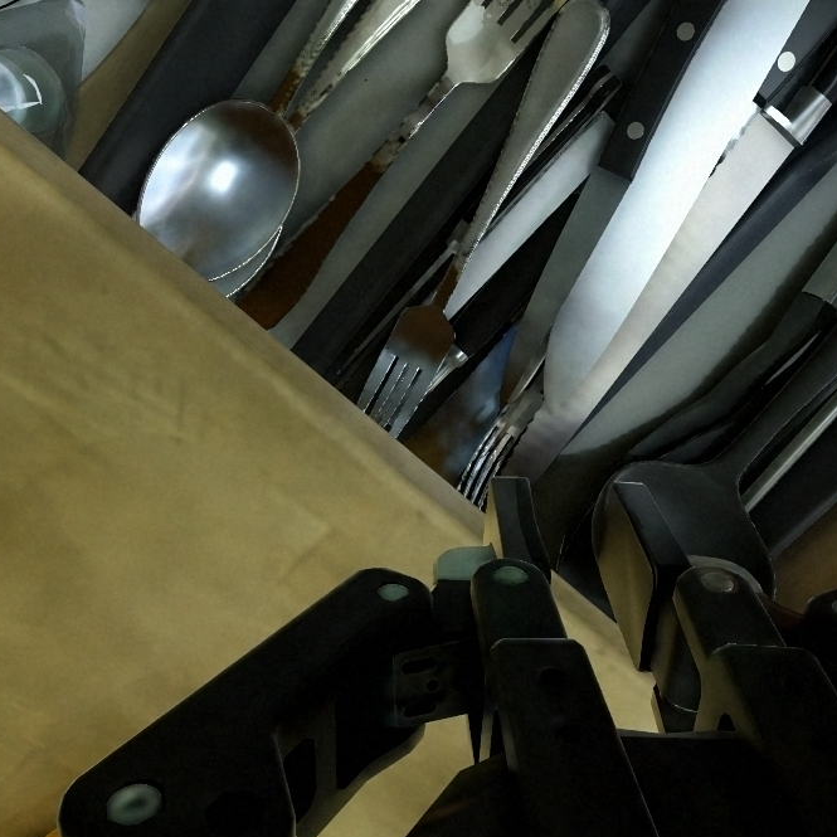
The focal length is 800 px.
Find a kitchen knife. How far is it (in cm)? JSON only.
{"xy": [623, 150], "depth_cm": 32.6}
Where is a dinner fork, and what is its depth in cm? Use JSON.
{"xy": [421, 342], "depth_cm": 36.2}
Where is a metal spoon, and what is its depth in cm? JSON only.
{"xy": [228, 144], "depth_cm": 33.3}
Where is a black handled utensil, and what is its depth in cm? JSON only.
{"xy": [590, 97], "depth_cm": 32.5}
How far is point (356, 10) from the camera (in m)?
0.324
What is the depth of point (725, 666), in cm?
10.0
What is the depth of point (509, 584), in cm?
12.0
